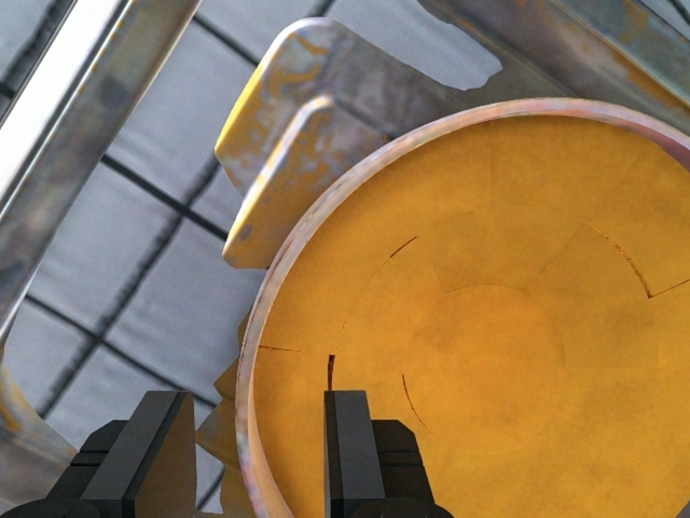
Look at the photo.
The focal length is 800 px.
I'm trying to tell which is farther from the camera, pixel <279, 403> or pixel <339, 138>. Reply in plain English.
Looks like pixel <339, 138>.

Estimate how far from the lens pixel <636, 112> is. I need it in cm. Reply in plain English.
Looks like 14.9 cm.

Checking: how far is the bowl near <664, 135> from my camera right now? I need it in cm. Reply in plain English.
15.1 cm from the camera.

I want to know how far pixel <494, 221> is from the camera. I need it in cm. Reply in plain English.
I'd say 16.1 cm.

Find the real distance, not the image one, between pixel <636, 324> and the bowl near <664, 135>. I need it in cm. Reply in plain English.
Around 4.1 cm, point to point.

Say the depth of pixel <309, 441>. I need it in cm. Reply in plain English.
Pixel <309, 441> sits about 16.3 cm away.

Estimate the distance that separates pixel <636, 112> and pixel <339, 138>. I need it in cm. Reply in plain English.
I'd say 7.2 cm.

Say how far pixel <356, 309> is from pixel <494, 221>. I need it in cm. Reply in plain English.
3.3 cm or so.

